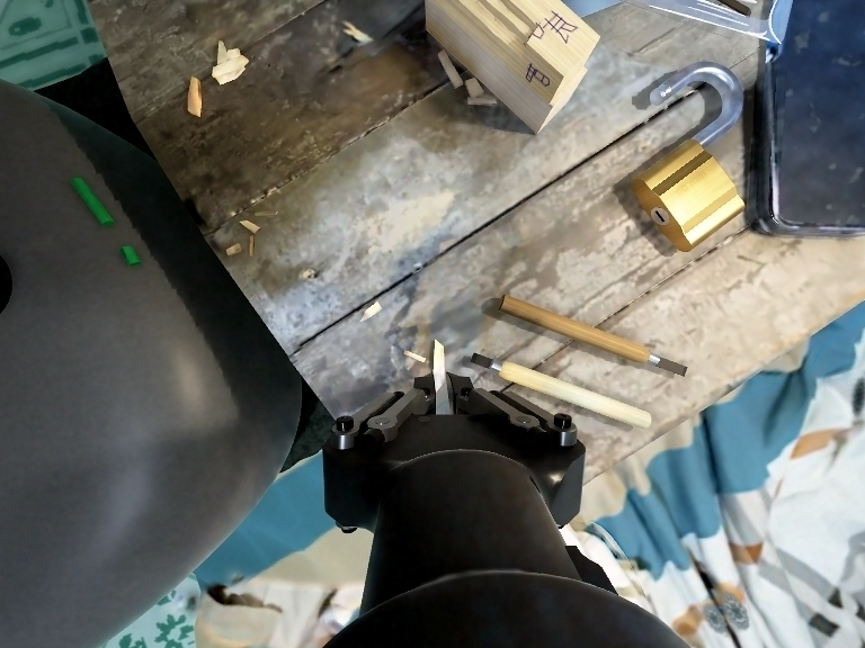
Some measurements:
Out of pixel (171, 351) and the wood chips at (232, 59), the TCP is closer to pixel (171, 351).
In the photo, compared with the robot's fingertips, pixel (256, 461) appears lower.
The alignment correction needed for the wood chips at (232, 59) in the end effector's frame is 141 mm left and 214 mm up.
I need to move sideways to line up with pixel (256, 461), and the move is 170 mm left.
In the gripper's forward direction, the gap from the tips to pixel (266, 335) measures 132 mm.
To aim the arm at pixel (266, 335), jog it 177 mm left and 1 mm up.
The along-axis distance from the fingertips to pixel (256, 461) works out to 76 mm.
